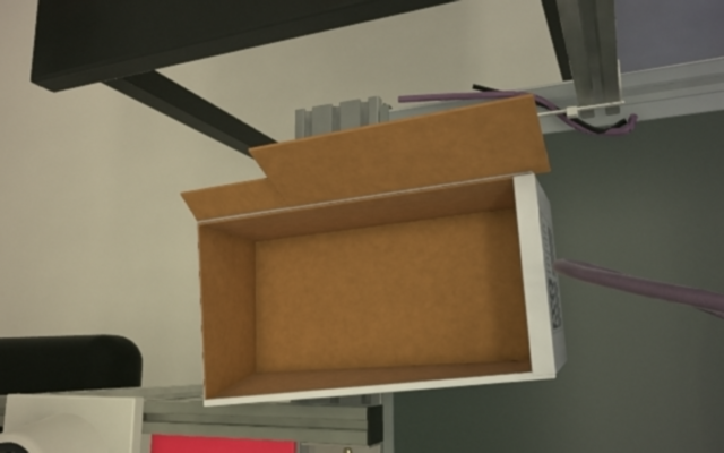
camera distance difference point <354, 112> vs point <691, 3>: 191 mm
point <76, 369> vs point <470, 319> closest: Point <470, 319>
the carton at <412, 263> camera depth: 550 mm
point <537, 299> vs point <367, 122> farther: Point <367, 122>
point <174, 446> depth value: 612 mm
